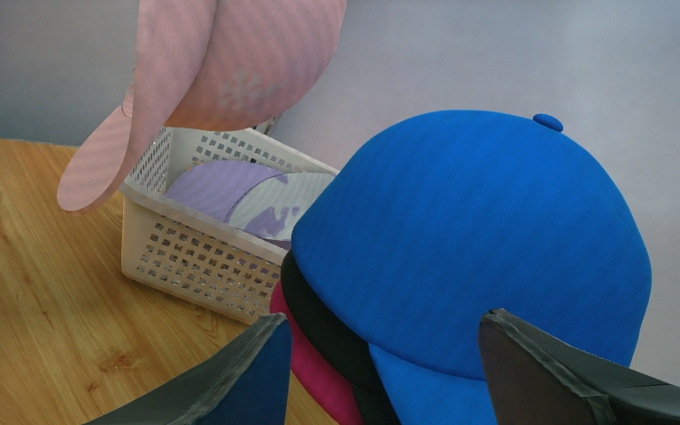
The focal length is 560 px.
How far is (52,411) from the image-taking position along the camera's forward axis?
0.358 metres

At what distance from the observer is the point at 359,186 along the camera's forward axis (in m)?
0.247

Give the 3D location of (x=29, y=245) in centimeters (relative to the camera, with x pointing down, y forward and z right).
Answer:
(2.8, 47.5, -26.5)

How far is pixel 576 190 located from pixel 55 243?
442mm

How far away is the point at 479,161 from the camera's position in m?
0.227

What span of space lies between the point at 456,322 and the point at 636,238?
0.092m

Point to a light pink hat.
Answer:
(205, 71)

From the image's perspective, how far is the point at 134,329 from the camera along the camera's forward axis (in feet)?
1.488

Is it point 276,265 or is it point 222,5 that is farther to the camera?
point 276,265

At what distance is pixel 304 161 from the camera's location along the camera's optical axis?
2.269 ft

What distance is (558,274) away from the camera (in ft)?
0.688

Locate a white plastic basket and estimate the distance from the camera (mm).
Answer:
(144, 196), 426 mm

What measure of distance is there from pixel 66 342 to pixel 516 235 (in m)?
0.345

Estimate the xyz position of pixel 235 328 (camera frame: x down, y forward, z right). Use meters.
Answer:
(0.108, 0.519, -0.098)

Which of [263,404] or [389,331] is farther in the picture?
[389,331]

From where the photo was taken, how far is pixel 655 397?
0.251 ft

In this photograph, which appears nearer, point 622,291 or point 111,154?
point 622,291

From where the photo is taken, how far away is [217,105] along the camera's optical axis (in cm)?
29.2

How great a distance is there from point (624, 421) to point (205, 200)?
1.917ft
